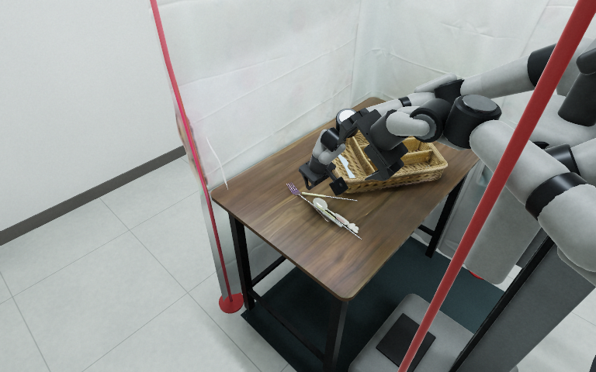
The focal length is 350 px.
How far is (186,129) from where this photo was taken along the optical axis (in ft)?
3.372

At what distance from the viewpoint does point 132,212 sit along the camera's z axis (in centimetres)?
214.1

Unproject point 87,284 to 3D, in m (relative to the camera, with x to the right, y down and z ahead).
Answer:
(-1.063, 0.499, 1.757)

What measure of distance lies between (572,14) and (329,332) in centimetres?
106.5

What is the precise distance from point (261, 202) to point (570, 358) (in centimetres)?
151.0

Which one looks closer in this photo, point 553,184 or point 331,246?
point 553,184

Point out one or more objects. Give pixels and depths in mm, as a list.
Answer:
- rabbit-handled spoon [318, 201]: 1144 mm

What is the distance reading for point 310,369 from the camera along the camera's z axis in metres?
1.456

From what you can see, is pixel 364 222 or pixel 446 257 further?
pixel 446 257

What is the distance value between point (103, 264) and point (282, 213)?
1.270 m

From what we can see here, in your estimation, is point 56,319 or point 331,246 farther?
point 56,319

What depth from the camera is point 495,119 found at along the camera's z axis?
47.5cm

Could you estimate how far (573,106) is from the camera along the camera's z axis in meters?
0.599

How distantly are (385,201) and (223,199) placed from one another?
1.765ft

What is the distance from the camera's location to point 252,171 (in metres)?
1.275

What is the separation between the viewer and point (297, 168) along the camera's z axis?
129.1 cm

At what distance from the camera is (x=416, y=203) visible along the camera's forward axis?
1155 millimetres

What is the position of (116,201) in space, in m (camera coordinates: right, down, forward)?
(-1.151, 0.101, 2.212)
